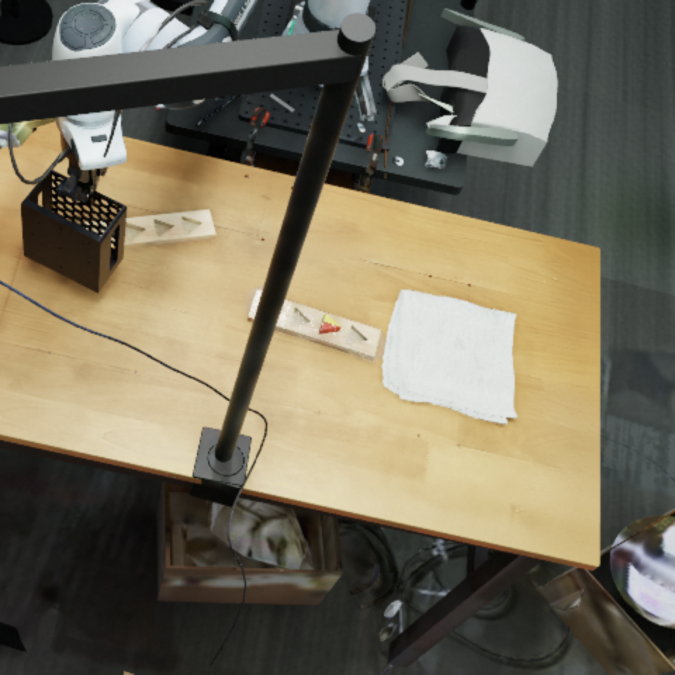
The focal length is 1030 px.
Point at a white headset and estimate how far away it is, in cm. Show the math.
Pixel: (501, 96)
Edge pixels: (398, 64), (553, 119)
Size in the image = √((553 − 398)² + (119 − 64)²) = 164 px
Actual size ≈ 31.8 cm
Depth = focal length × actual size / size in the image = 1030 × 31.8 / 164 = 199.7 cm
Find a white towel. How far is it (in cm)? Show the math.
Pixel: (477, 362)
Edge pixels: (386, 341), (512, 368)
Size in the image = √((512 − 386)² + (368 − 341)²) = 129 px
Actual size ≈ 21.1 cm
Depth = focal length × actual size / size in the image = 1030 × 21.1 / 129 = 168.5 cm
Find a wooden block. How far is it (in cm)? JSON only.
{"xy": [303, 319], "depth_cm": 165.8}
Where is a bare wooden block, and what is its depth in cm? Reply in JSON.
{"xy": [169, 222], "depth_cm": 172.2}
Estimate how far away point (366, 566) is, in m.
2.400
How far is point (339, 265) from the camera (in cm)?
174.5
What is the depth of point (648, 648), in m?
2.162
